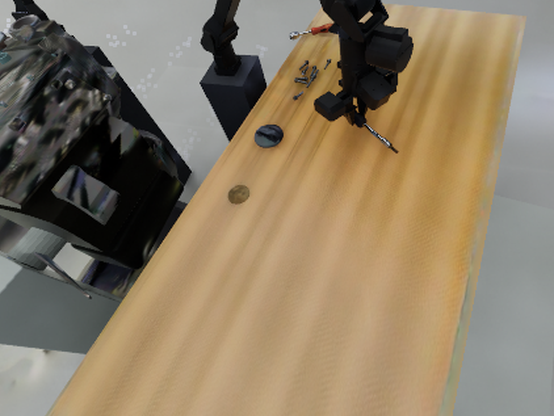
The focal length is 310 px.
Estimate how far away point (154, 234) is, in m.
1.069
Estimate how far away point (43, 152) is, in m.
0.685
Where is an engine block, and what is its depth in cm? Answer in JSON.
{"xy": [41, 156], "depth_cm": 68.1}
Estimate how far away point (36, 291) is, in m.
0.798
